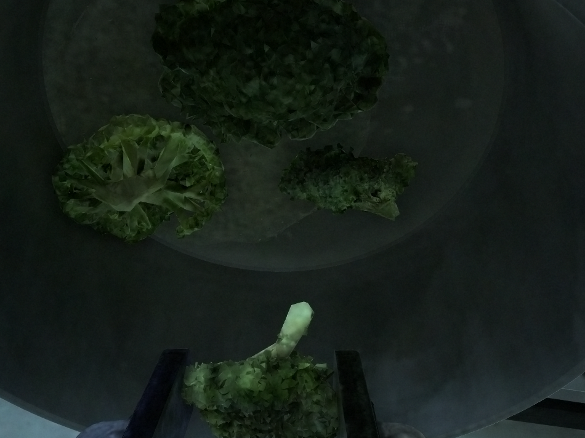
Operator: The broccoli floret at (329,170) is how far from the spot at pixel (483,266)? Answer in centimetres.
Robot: About 7.4 centimeters, straight-line.
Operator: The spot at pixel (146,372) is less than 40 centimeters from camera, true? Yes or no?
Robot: Yes
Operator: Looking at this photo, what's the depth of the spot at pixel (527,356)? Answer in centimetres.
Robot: Maybe 17.1 centimeters.
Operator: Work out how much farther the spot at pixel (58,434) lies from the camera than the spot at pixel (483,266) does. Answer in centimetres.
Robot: Estimated 16.7 centimeters.
